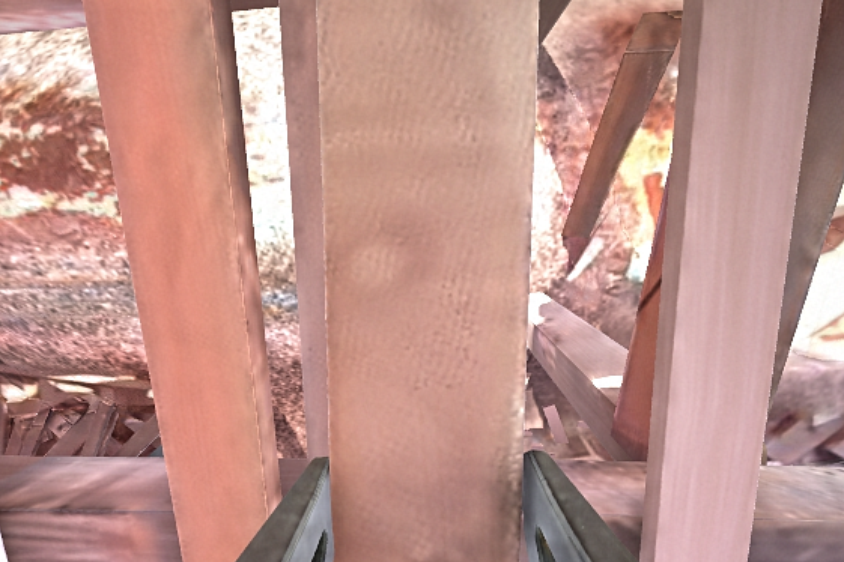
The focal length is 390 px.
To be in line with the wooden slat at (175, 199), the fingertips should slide 3.2 inches left.
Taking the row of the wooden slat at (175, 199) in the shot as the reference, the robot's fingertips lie below it.
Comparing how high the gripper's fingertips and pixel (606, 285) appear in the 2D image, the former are lower.
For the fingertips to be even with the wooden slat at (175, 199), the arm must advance 2.6 inches.
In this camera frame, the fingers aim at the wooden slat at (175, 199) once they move up.
